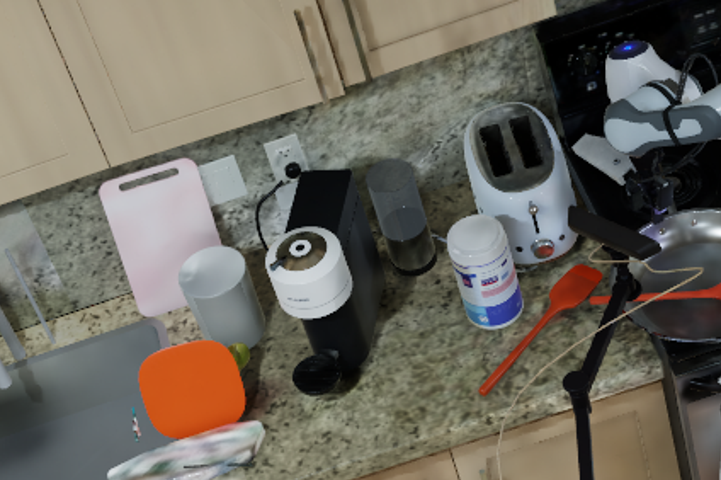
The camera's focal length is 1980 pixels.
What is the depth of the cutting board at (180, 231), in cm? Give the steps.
Physical span ≈ 19.6 cm
Opposite edges: (119, 252), (214, 220)
Span in pixels = sqrt((214 - 119)^2 + (252 - 220)^2) = 100 px
Depth = focal length * physical span / span in pixels = 1980 * 19.6 / 100 = 388.1 cm
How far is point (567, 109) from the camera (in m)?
3.776
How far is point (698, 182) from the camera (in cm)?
368.6
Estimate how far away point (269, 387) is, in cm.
372.9
